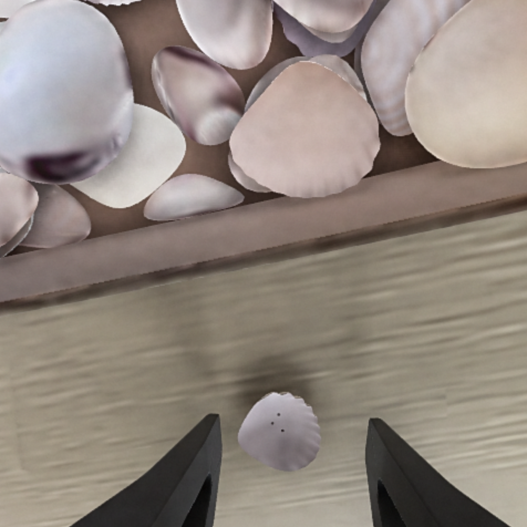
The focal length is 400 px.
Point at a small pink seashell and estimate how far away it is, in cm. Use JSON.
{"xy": [289, 431], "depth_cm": 11.9}
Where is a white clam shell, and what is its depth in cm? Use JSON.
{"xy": [39, 97], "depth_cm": 7.3}
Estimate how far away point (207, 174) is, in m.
0.09
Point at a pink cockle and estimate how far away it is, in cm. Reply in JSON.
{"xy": [290, 140], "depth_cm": 7.5}
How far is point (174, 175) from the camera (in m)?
0.09
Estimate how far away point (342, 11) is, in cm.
6.5
